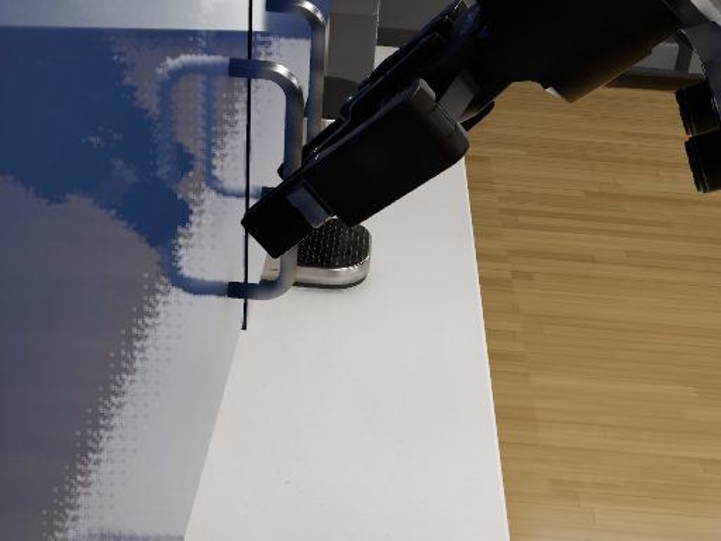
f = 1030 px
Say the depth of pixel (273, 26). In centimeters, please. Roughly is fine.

54

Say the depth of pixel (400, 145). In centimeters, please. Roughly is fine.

33

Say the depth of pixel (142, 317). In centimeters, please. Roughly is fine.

28

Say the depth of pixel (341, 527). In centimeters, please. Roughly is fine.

121

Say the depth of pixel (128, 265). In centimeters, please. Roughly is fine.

26

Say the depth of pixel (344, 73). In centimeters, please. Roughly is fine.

228

